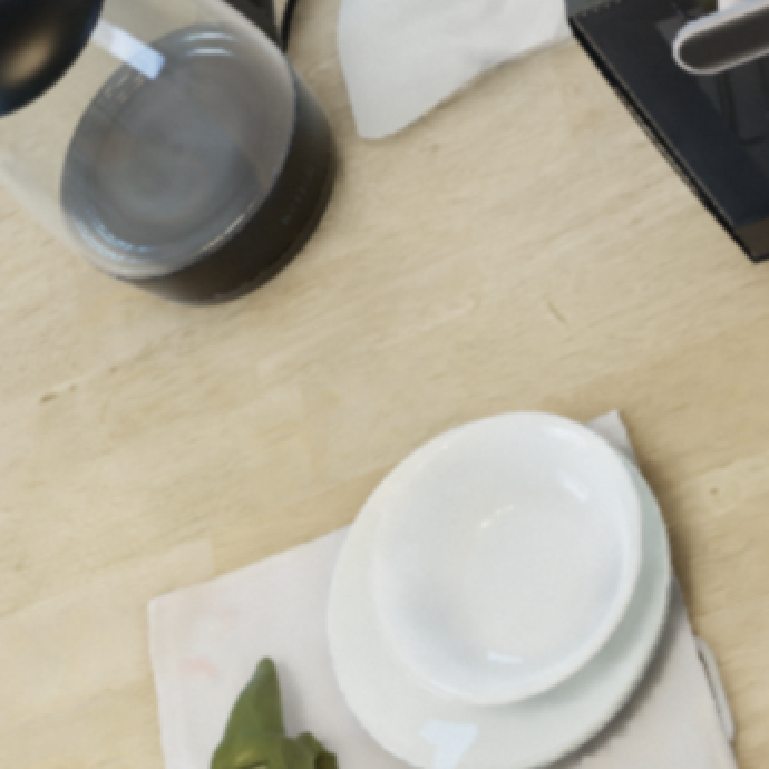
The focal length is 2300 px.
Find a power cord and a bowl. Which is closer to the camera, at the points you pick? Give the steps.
Power cord: pixel (288, 18), depth ≈ 131.1 cm
Bowl: pixel (513, 598), depth ≈ 104.9 cm
Compare the depths: 104.9 < 131.1
Closer to the camera: bowl
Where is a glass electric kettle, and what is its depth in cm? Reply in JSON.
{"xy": [217, 166], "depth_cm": 116.2}
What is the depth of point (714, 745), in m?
0.969
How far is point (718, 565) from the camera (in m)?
1.011
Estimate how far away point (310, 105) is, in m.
1.227
